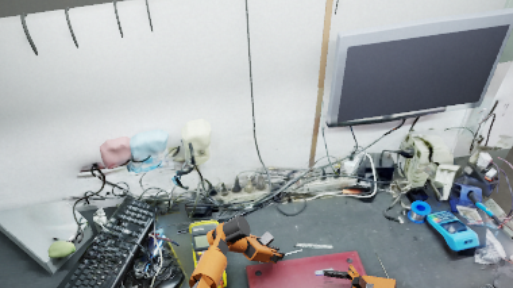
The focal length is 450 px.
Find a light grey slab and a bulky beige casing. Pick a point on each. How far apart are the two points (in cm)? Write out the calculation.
Light grey slab: at (37, 230), depth ≈ 144.6 cm
Bulky beige casing: at (431, 148), depth ≈ 143.5 cm
Gap in the image plane ≈ 129.7 cm
Depth gap = 144.6 - 143.5 = 1.1 cm
Straight-line distance = √(gap in the image plane² + depth gap²) = √(129.7² + 1.1²) = 129.7 cm
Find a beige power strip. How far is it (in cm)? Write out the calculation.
Position in the image: (263, 189)
Opposite edges: (209, 193), (268, 185)
Size in pixels = √((268 - 209)² + (193 - 185)²) = 60 px
Actual size ≈ 20.9 cm
Depth = focal length · actual size / size in pixels = 450 · 20.9 / 60 = 156.8 cm
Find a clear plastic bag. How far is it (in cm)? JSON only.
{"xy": [483, 257], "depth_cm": 130.8}
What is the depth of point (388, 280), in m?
1.16
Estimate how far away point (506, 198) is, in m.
2.40
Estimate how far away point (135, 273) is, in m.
1.38
